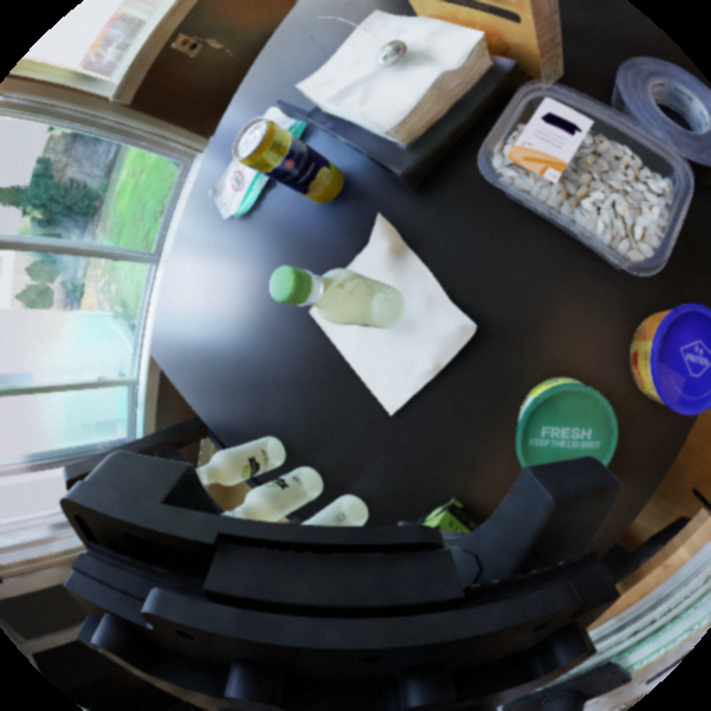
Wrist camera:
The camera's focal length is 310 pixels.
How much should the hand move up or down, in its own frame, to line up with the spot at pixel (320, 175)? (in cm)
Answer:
23.0 cm up
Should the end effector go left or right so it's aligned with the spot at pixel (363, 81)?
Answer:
right
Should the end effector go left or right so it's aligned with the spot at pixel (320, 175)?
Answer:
left
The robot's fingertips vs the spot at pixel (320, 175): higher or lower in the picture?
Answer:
lower
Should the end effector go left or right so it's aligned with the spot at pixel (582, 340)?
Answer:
right
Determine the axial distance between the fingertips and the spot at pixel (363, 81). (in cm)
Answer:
about 23.0 cm
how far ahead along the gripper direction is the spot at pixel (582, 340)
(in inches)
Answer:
about 4.6 in
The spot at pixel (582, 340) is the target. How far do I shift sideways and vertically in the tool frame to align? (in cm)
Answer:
21.8 cm right; 6.7 cm up
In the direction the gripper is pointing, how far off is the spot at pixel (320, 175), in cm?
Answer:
about 26.4 cm
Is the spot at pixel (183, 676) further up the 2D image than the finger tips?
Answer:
no
